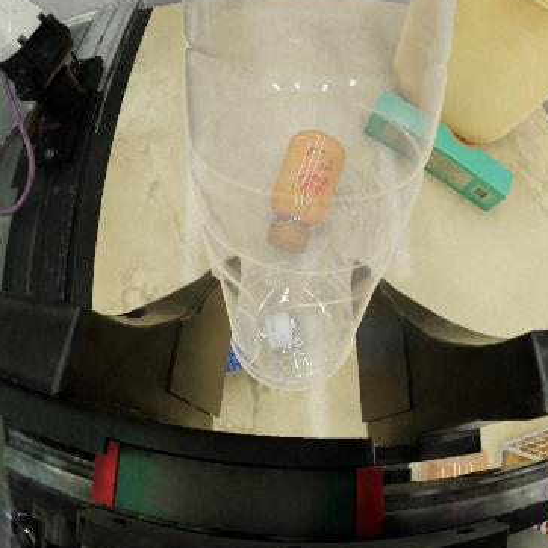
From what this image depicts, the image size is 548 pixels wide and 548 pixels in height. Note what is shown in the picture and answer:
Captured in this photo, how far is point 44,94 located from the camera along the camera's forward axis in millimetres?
303

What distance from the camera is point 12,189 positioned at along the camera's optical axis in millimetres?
356

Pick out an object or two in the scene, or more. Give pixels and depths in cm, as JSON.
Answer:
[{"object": "teal long box", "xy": [463, 156], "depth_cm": 31.2}]

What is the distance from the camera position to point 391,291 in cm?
10.8

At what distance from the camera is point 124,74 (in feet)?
1.362

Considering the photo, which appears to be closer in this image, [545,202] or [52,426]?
[52,426]

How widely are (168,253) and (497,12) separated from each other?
409 mm

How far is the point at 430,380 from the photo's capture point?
2.68 inches

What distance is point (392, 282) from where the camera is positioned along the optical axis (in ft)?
1.096

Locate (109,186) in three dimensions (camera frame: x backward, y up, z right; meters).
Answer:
(-0.361, 0.104, -0.203)

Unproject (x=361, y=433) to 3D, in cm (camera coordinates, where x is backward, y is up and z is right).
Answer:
(-30.3, -16.4, 8.7)

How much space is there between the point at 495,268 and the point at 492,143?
0.191 meters

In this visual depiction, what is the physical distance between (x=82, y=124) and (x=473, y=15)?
488 millimetres

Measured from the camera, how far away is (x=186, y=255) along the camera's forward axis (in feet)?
1.123

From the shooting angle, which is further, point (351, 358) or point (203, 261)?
point (203, 261)

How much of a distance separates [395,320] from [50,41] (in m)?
0.425

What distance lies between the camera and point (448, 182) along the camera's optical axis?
0.351m
